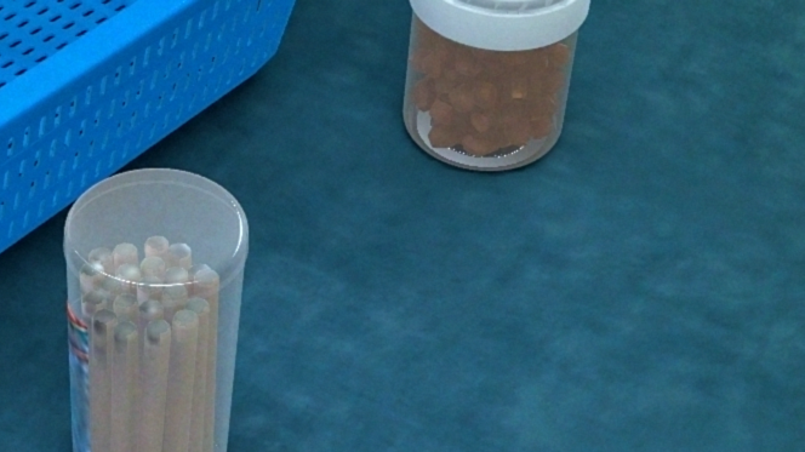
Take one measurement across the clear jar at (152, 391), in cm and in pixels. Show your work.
Real size ≈ 5.1 cm
Opposite edges: (70, 391), (231, 392)
Size in pixels = √((231 - 70)² + (392 - 391)²) = 161 px
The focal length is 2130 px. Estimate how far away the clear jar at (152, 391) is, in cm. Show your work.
Distance from the camera = focal length × real size / size in pixels = 2130 × 5.1 / 161 = 67.5 cm
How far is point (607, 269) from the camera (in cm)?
79.5
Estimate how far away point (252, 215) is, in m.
0.816
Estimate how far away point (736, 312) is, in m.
0.779
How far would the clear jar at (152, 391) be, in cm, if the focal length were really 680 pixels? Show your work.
Distance from the camera = focal length × real size / size in pixels = 680 × 5.1 / 161 = 21.5 cm
